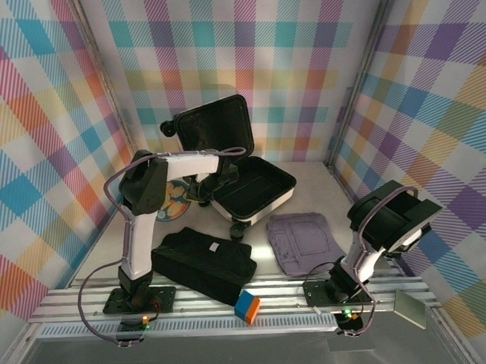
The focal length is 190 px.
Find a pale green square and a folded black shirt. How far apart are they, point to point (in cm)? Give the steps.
Pale green square: at (414, 308), depth ≈ 57.7 cm
Folded black shirt: at (187, 254), depth ≈ 70.4 cm
Offset across the image ≈ 72.8 cm
Depth offset = 70.4 - 57.7 = 12.7 cm
Straight-line distance = √(offset across the image² + depth offset²) = √(72.8² + 12.7²) = 73.9 cm
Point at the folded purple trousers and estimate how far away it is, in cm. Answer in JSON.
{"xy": [314, 247], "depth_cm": 72.2}
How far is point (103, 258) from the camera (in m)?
0.710
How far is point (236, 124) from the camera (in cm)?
96.1
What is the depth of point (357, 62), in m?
0.903
